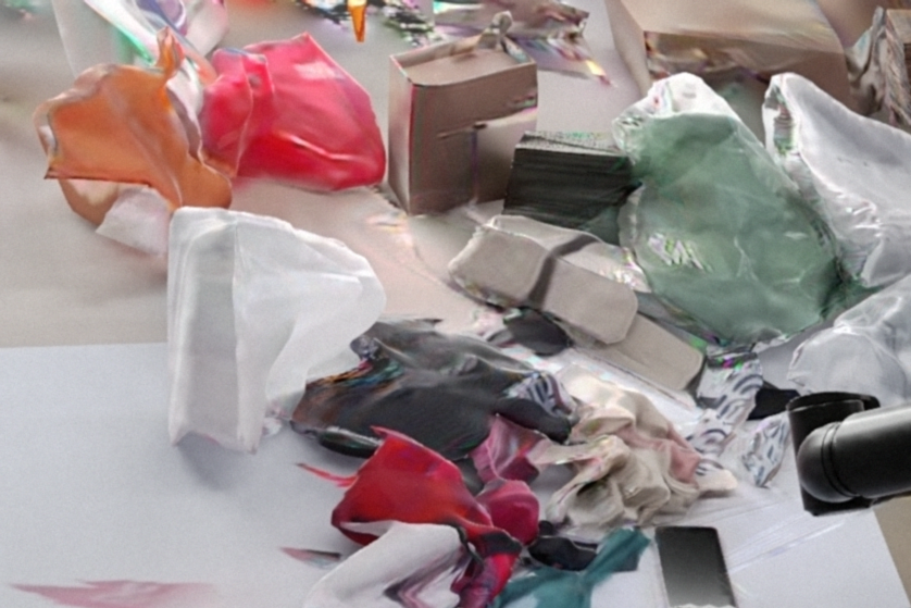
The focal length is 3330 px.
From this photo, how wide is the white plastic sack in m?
~0.22 m
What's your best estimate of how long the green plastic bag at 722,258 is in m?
~0.37 m
